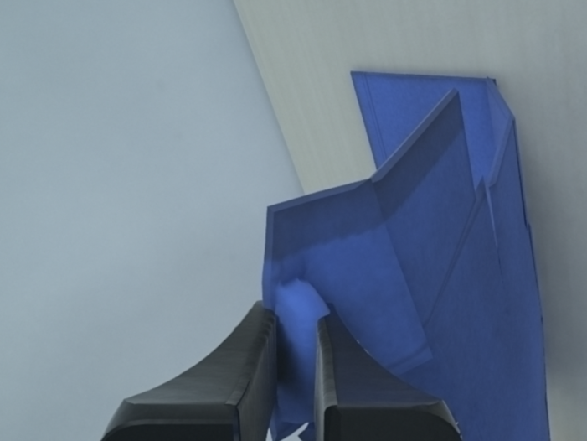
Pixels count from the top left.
**distance from camera to the surface at [366, 278] (cm)?**
The estimated depth of the surface at [366, 278] from the camera is 16.3 centimeters.

**distance from camera to the surface at [320, 136] (cm)?**
The estimated depth of the surface at [320, 136] from the camera is 57.1 centimeters.

**distance from camera to the surface at [357, 187] (cm)?**
The estimated depth of the surface at [357, 187] from the camera is 15.3 centimeters.

**distance from camera to the surface at [522, 433] (cm)?**
The estimated depth of the surface at [522, 433] from the camera is 31.8 centimeters.

**distance from camera to the surface at [512, 42] (cm)?**
The estimated depth of the surface at [512, 42] from the camera is 34.3 centimeters.

**distance from camera to the surface at [289, 35] (cm)?**
The estimated depth of the surface at [289, 35] from the camera is 51.8 centimeters.

